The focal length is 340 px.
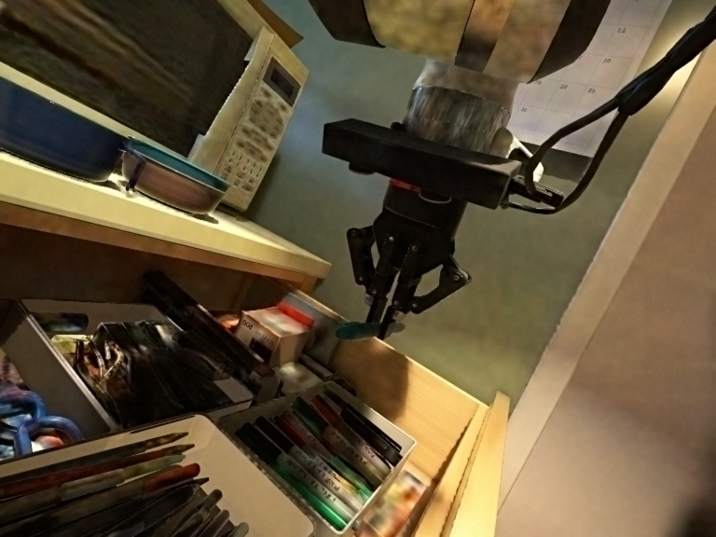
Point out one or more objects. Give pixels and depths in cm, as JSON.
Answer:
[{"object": "dark pen", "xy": [93, 458], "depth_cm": 23.8}, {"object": "marker", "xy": [268, 447], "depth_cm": 32.9}, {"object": "pink bowl", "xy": [204, 196], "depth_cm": 39.2}, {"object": "dark blue bowl", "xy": [95, 153], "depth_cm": 29.1}]

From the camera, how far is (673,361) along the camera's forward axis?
1.499ft

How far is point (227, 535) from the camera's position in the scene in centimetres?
24.9

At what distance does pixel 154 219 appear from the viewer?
1.166 ft

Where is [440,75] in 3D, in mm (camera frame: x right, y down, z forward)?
(64, -149, 265)

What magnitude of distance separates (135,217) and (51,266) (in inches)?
7.27

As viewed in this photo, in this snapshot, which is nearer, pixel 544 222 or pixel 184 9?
pixel 184 9

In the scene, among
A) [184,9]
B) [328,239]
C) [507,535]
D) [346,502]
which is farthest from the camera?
[328,239]

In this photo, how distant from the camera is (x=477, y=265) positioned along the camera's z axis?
1.858 ft

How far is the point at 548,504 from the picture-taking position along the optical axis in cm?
49.1

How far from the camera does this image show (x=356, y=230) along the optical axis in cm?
35.0

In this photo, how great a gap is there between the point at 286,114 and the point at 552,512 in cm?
75.0

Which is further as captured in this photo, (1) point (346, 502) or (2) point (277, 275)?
(2) point (277, 275)

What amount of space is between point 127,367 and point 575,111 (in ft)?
2.249

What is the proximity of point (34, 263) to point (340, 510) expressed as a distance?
441 mm

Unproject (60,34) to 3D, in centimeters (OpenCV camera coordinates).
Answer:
(-30.9, -24.3, 35.6)

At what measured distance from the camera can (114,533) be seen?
7.60 inches

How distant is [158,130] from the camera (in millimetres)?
466
